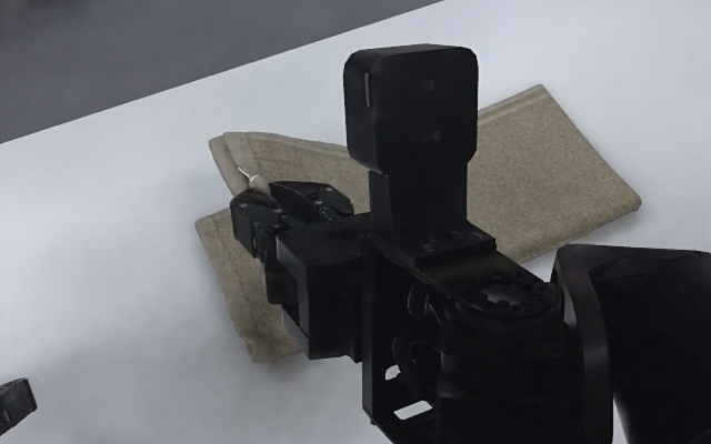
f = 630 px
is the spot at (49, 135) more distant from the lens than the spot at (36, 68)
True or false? false
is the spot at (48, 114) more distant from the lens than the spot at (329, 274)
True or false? true
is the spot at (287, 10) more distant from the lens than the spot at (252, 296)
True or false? true
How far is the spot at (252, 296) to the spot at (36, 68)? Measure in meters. 1.66 meters
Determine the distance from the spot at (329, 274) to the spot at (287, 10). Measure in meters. 1.75 meters
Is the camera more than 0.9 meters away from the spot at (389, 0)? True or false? true
